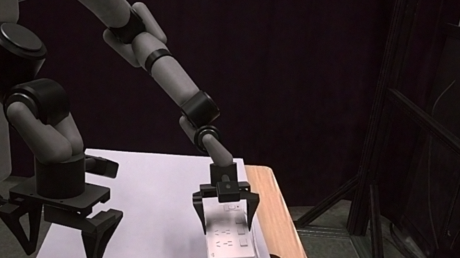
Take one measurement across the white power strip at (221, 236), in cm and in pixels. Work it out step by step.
True size ≈ 8.9 cm
Edge pixels: (206, 238), (249, 234)
Size in pixels = √((249 − 206)² + (238 − 234)²) = 43 px
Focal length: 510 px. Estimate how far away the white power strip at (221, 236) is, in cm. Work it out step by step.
Distance from the camera = focal length × true size ÷ size in pixels = 510 × 8.9 ÷ 43 = 105.6 cm
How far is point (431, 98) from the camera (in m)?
2.298
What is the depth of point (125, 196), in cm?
133.2
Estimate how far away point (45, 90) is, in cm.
56.1
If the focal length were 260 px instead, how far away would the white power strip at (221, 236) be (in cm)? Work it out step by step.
Distance from the camera = focal length × true size ÷ size in pixels = 260 × 8.9 ÷ 43 = 53.8 cm
